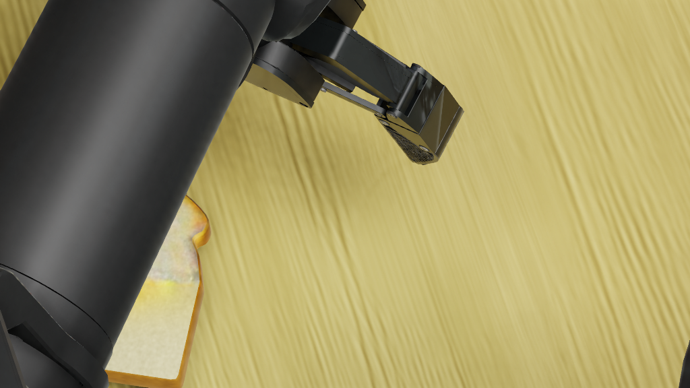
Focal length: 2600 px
The surface at (261, 142): more than 1 meter from the lens or not? Reply YES or NO.
YES
Estimate how far from the lens the surface at (58, 126) is.
roughly 0.87 meters
Estimate how far from the lens the surface at (321, 242) is.
roughly 1.38 meters
What's the distance between the surface at (261, 142) and the surface at (444, 382)?
roughly 0.17 meters
Along the viewing direction, how far away is the surface at (444, 382)?
roughly 1.34 meters
What's the z-distance of the surface at (132, 263) from the camera?
roughly 0.88 meters
How far away from the viewer does the surface at (385, 357) sit?
roughly 1.35 meters
